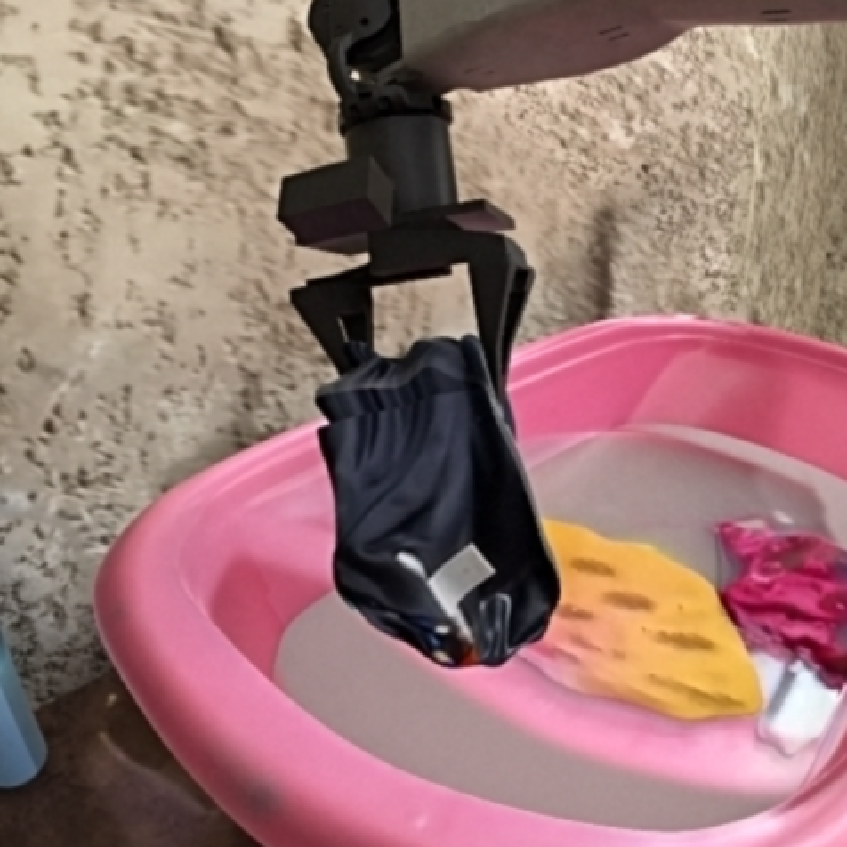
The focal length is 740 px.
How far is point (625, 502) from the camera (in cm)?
66.7
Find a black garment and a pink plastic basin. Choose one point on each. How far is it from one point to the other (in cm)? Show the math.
Black garment: pixel (426, 474), depth: about 31.9 cm
Pink plastic basin: pixel (687, 844), depth: about 21.8 cm
Difference across the image: about 15.3 cm
Depth difference = 31.9 - 21.8 = 10.1 cm
Distance = sqrt(difference across the image^2 + depth difference^2) = sqrt(15.3^2 + 10.1^2) = 18.3 cm
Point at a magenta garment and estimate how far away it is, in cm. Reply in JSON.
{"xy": [787, 605], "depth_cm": 49.5}
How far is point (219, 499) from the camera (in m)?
0.446
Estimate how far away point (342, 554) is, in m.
0.312
